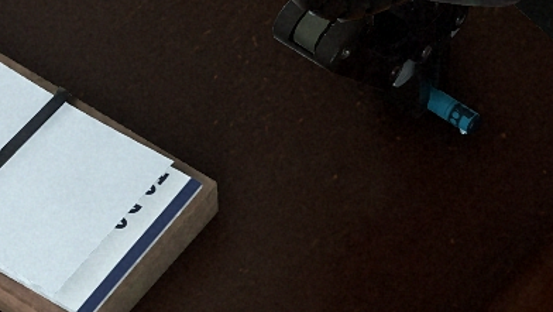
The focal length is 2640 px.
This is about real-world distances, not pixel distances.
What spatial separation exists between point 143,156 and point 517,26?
0.532 feet

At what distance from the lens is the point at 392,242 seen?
37.77 inches

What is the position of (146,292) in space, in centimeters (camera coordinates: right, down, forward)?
(-4.7, 4.9, 94.7)

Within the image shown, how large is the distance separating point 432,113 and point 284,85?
0.188ft

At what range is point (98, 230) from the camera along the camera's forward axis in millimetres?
934

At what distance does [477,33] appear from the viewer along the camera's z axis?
1016 mm

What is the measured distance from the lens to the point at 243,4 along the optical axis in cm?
102.5

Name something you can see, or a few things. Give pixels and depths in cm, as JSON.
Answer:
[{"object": "crayon", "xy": [445, 102], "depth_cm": 98.1}]

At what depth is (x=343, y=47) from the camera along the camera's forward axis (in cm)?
88.9

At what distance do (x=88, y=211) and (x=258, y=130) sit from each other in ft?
0.27

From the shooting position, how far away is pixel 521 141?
3.233 feet

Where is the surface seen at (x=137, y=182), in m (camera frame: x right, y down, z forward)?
(-0.050, 0.010, 0.946)

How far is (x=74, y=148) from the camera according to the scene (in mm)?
957

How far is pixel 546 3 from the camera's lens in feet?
2.60

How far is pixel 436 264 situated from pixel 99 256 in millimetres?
122
